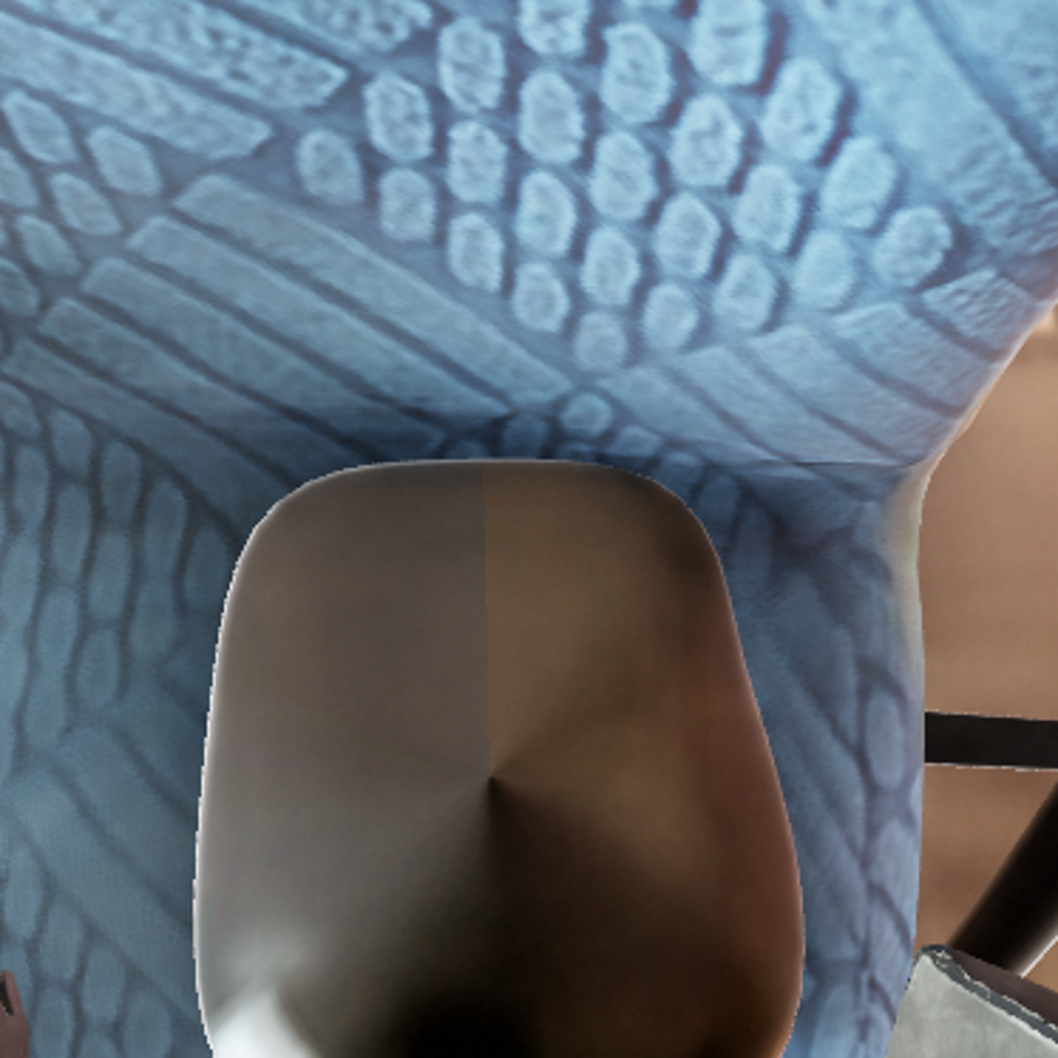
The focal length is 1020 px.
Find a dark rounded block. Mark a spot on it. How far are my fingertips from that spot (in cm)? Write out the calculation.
Where the fingertips would meet: at (458, 1037), depth ≈ 9.1 cm
Dark rounded block: at (398, 707), depth ≈ 12.1 cm
Forward = object depth - fingertip depth = 12.1 - 9.1 = 3.0 cm
Right of the fingertips ≈ -0.7 cm
Down from the fingertips ≈ -2.9 cm
Distance = sqrt(forward^2 + right^2 + down^2) = sqrt(3.0^2 + (-0.7)^2 + (-2.9)^2) = 4.2 cm
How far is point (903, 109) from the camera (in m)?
0.08
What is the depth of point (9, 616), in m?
0.17
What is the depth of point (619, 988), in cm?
11.3
